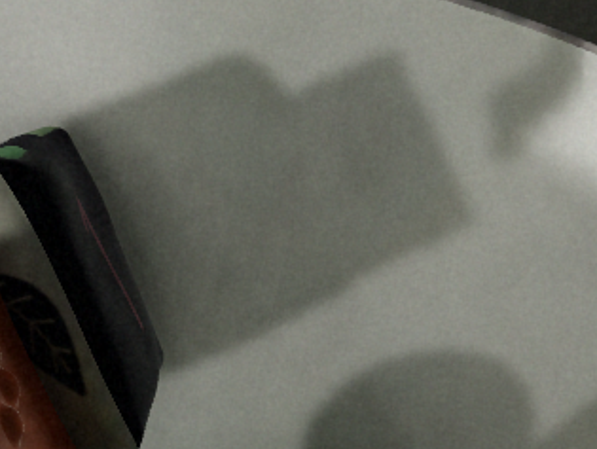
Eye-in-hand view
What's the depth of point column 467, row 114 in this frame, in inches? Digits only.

11.8

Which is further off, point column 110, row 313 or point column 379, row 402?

point column 379, row 402

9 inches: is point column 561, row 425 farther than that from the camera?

yes

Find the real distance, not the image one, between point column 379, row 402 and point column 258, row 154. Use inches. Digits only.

3.3

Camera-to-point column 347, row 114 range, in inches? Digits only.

11.6

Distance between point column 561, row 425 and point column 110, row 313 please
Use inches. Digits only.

6.2

